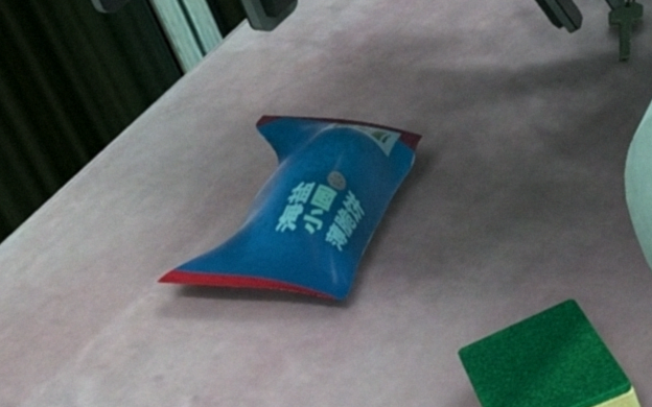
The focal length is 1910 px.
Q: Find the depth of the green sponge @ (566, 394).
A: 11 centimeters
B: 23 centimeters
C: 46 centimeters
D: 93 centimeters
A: D
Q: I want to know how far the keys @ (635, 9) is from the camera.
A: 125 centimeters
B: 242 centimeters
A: A
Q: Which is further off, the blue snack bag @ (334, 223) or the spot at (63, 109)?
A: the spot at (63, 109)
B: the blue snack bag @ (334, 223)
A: A
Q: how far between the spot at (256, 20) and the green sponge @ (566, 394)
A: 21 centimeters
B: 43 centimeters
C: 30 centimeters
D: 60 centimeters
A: C
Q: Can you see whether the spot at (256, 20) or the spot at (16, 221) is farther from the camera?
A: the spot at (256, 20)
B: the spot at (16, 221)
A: B
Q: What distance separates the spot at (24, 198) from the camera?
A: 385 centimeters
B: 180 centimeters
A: B
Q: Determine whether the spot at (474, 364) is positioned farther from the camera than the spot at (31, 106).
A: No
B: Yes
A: A
